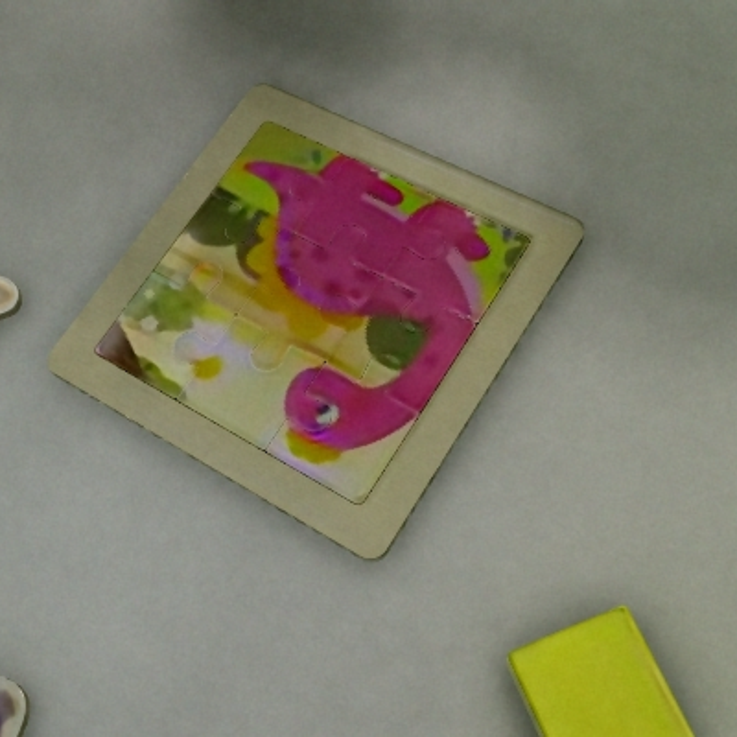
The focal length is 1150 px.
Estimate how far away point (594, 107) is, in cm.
33.1
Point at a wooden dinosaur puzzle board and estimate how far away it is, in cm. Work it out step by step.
Position in the image: (129, 393)
Edges: (209, 467), (411, 145)
Size in the image = sqrt((411 - 209)^2 + (467 - 145)^2) = 380 px
Actual size ≈ 11.0 cm
Distance from the camera = focal length * actual size / size in the image = 1150 * 11.0 / 380 = 33.3 cm
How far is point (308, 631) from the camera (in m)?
0.283
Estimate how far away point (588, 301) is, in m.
0.307
